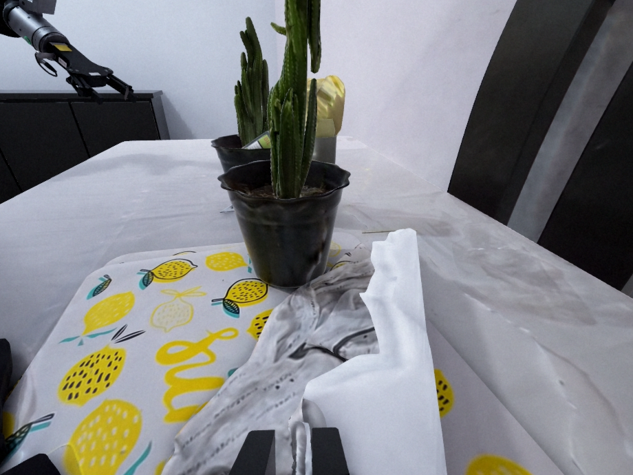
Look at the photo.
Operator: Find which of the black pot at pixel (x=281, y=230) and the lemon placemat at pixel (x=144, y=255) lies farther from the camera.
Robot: the lemon placemat
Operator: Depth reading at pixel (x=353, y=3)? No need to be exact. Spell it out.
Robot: one hundred four centimetres
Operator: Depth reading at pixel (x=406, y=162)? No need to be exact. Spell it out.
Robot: eighty-nine centimetres
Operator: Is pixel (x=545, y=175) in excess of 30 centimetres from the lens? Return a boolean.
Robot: true
